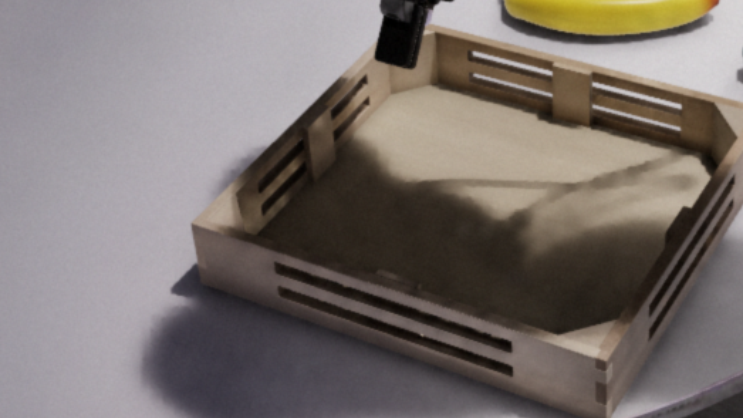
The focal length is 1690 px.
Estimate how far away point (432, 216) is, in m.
1.185
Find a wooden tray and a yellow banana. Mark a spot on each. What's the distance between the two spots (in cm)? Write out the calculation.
Wooden tray: pixel (439, 189), depth ≈ 121.0 cm
Yellow banana: pixel (550, 0), depth ≈ 136.1 cm
Gap in the image plane ≈ 16.7 cm
Depth gap = 136.1 - 121.0 = 15.1 cm
Distance = √(gap in the image plane² + depth gap²) = √(16.7² + 15.1²) = 22.5 cm
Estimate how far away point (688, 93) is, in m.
1.209
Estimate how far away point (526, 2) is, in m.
1.372
